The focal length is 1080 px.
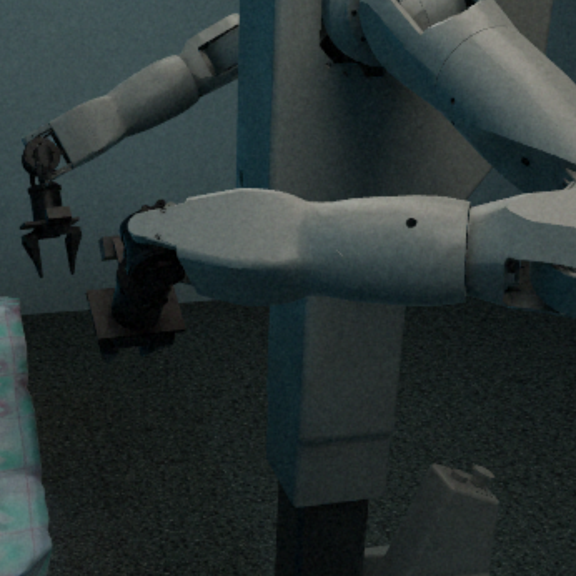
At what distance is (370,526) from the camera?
286.2 cm

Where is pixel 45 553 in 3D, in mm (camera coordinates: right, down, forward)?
(-300, 330, 1301)

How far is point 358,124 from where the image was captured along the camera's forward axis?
1.471 metres

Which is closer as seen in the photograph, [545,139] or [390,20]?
[545,139]

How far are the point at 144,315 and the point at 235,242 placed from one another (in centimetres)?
17.8

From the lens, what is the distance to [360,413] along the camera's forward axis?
1643 mm

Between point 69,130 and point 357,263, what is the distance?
3.564 feet

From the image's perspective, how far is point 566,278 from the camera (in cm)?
98.1

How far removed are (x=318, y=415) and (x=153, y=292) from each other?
541mm

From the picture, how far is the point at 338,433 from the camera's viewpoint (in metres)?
1.645

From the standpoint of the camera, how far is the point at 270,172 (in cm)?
146.3

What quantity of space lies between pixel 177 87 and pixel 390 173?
64.6cm

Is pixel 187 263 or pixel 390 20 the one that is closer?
pixel 187 263

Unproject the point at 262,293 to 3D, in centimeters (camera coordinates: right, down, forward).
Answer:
(-2.6, 0.6, 108.1)

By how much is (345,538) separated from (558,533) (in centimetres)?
129.6

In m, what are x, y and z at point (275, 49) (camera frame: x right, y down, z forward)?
(-0.017, -0.302, 1.404)

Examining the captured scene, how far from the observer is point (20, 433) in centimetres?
156.8

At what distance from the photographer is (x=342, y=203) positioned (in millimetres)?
1054

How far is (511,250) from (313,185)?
530 millimetres

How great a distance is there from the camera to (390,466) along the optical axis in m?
3.158
